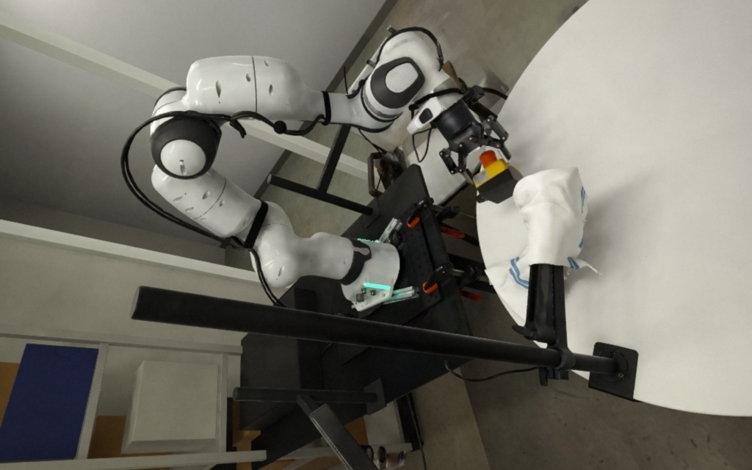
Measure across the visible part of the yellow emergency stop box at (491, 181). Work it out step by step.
Physical size ≈ 10.9 cm
Edges: (479, 203), (504, 161)
Size in the image = √((504 − 479)² + (203 − 161)²) = 49 px
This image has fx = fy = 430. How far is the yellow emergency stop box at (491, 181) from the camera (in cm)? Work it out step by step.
Depth = focal length × physical size / size in the image = 430 × 10.9 / 49 = 95.7 cm
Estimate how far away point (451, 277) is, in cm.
103.5
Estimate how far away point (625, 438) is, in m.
1.349
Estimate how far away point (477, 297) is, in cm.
114.6
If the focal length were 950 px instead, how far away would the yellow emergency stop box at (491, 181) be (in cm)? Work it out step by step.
Depth = focal length × physical size / size in the image = 950 × 10.9 / 49 = 211.3 cm
